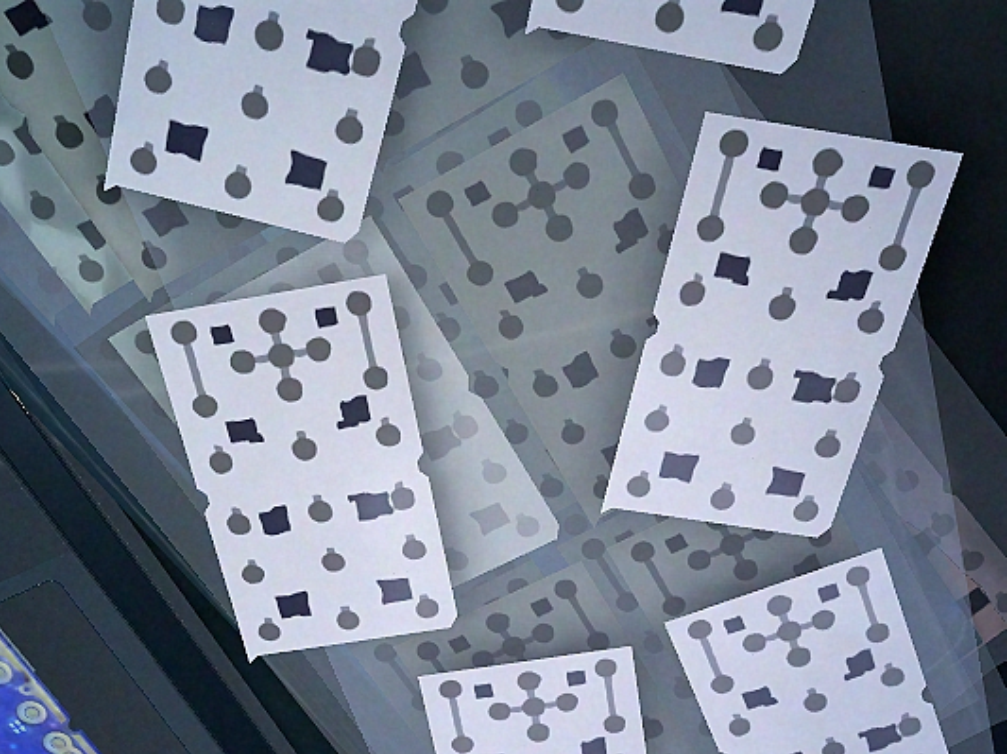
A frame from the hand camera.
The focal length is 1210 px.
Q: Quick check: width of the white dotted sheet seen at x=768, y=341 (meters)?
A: Approximately 0.043 meters
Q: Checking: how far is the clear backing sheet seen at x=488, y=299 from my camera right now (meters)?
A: Approximately 0.215 meters
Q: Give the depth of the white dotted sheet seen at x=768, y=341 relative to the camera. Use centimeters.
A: Approximately 21.7 centimeters
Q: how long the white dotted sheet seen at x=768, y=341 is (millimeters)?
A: Approximately 76 millimeters
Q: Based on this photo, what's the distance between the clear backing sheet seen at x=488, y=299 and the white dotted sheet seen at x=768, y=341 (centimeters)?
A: Approximately 5.1 centimeters
